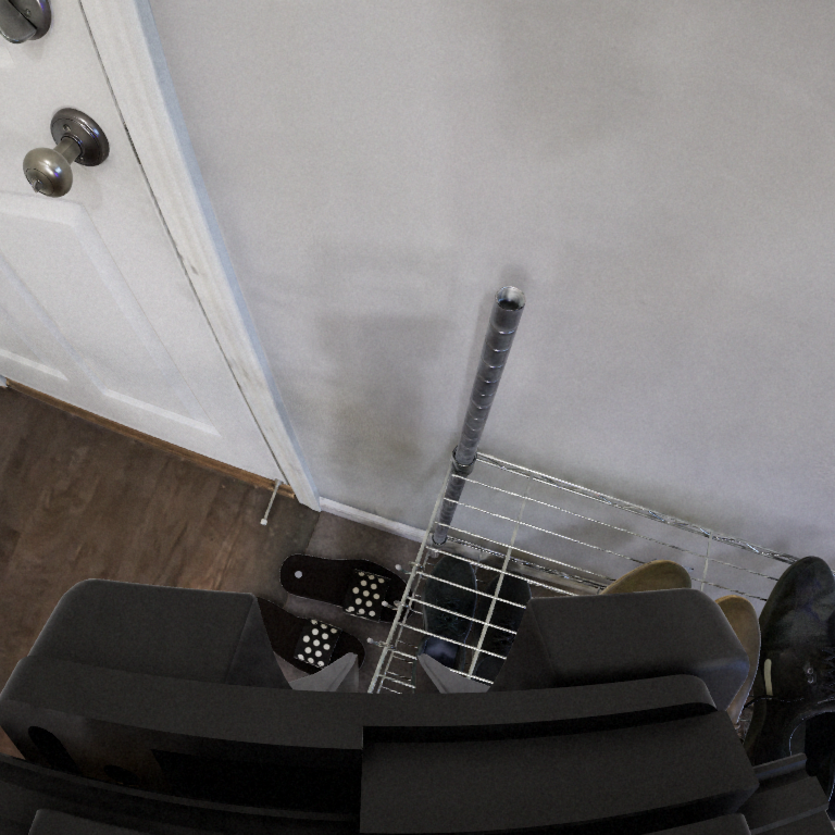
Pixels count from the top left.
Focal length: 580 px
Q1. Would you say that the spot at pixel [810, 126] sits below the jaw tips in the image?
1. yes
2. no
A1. 2.

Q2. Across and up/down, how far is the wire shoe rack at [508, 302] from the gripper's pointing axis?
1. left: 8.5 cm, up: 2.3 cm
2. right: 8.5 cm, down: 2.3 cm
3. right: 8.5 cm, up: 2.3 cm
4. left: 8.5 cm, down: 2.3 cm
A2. 3.

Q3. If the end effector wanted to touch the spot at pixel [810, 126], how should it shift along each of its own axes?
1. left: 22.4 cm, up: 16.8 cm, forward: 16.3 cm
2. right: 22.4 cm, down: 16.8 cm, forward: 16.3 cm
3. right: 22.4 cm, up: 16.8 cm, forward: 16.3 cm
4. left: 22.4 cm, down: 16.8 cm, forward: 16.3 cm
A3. 3.

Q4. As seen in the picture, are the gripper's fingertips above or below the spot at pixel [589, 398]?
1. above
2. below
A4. 2.

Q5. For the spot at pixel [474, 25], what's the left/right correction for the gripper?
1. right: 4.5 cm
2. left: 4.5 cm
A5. 1.

